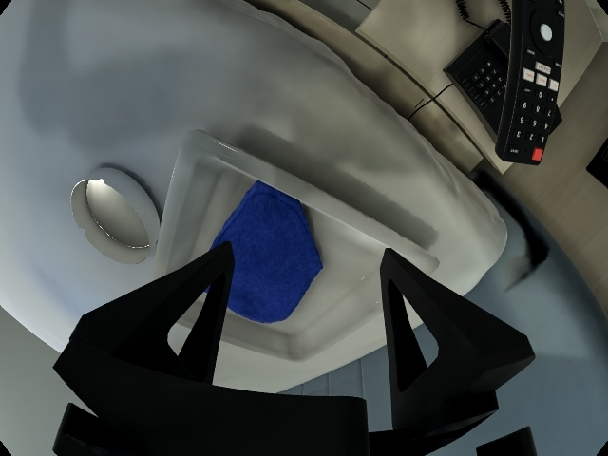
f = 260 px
please estimate depth for point (x=517, y=130)
Report lengths in cm. Return JSON.
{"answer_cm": 12.3}
In this image, is the black tv remote near (x=526, y=43) over 5 cm away from the camera? Return JSON.
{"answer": true}
In the actual world, point (x=313, y=29) is how far from the ashtray near (x=110, y=221)? Report lengths in cm. Return JSON.
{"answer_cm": 38.8}
Is the distance from the camera to point (x=179, y=307) greater than the distance to the ashtray near (x=110, y=221)? Return JSON.
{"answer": false}
So how far away from us is point (x=543, y=161) in this picture? Report lengths in cm. Return JSON.
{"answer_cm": 30.0}
Length of the straight line joining point (x=543, y=161) and the black tv remote near (x=526, y=43)? Report lengths in cm. Return JSON.
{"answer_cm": 35.7}
Based on this photo, what's the distance between point (x=402, y=215) and point (x=527, y=346)? Report lengths in cm. Return JSON.
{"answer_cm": 20.1}
